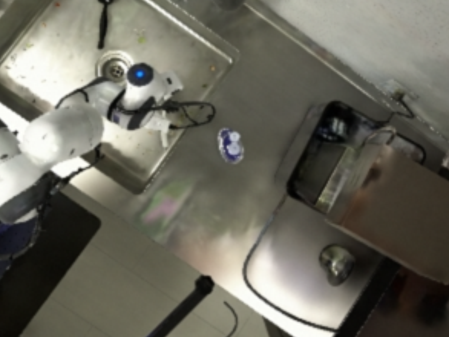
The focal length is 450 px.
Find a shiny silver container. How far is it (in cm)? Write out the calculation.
Pixel: (336, 261)
Endpoints: (326, 272), (347, 251)
Size in the image = sqrt((347 - 326)^2 + (272 - 251)^2) = 30 px
Physical size ≈ 8.7 cm
Distance from the camera = focal length * physical size / size in the image = 450 * 8.7 / 30 = 130.5 cm
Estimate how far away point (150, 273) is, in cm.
217.2
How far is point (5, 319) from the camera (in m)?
1.270
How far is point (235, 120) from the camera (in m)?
1.371
